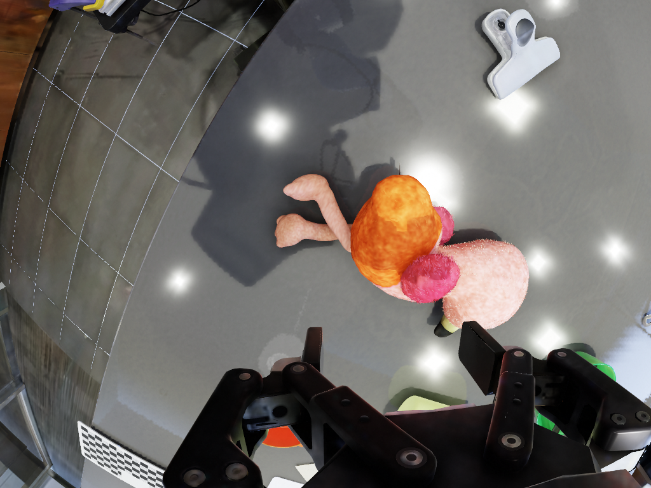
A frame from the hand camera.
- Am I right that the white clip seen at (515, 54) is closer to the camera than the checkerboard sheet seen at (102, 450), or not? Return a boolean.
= True
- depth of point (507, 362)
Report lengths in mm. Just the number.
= 105
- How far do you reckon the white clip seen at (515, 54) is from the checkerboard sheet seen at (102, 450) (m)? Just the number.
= 0.890
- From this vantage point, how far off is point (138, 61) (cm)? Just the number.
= 112.5
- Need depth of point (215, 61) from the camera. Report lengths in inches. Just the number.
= 43.6
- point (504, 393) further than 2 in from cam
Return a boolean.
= True
